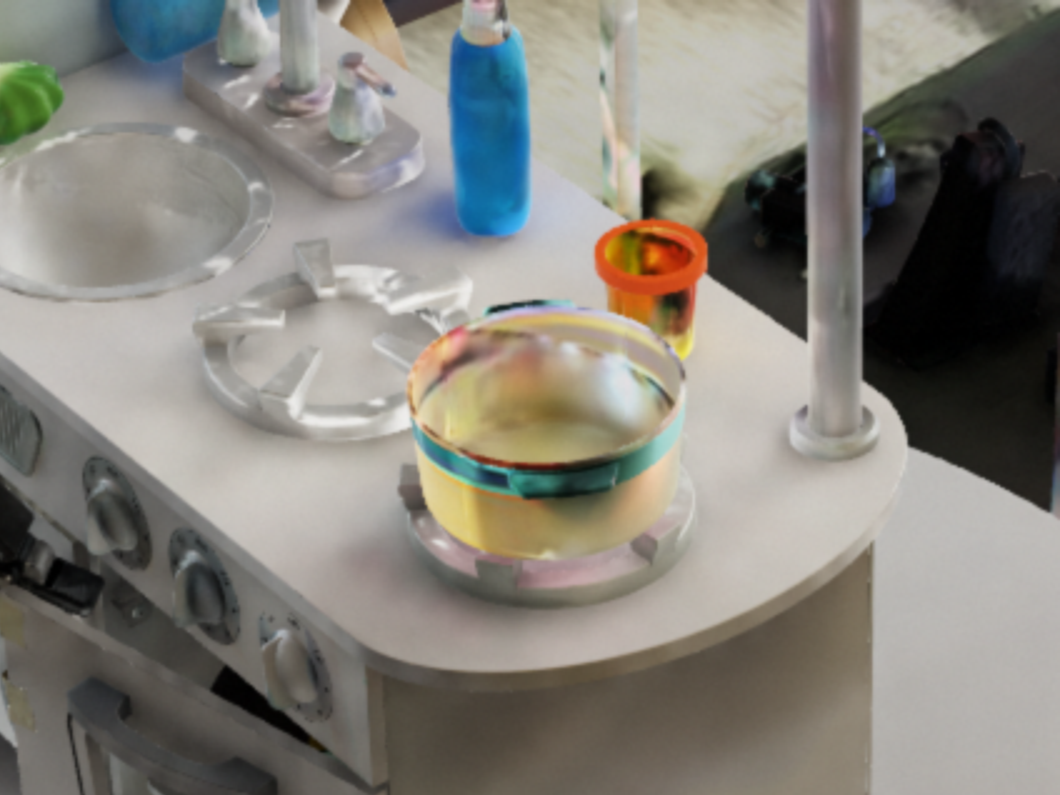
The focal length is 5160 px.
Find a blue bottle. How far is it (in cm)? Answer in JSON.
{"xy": [496, 136], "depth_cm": 252.9}
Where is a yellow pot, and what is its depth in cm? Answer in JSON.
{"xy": [518, 423], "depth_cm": 239.1}
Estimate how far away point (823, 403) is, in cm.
239.8
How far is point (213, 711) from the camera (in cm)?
242.9
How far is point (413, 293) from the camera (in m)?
2.487
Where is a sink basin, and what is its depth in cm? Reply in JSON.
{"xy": [168, 183], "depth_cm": 266.7}
